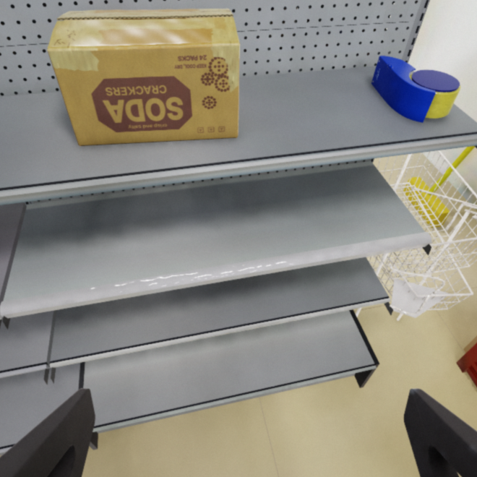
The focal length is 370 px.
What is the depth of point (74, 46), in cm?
49.3
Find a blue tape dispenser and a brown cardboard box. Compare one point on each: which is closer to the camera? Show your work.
Blue tape dispenser: pixel (423, 98), depth ≈ 63.9 cm
Brown cardboard box: pixel (142, 63), depth ≈ 51.6 cm
Depths: 51.6 < 63.9
Closer to the camera: brown cardboard box
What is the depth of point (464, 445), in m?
0.090
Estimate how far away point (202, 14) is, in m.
0.561
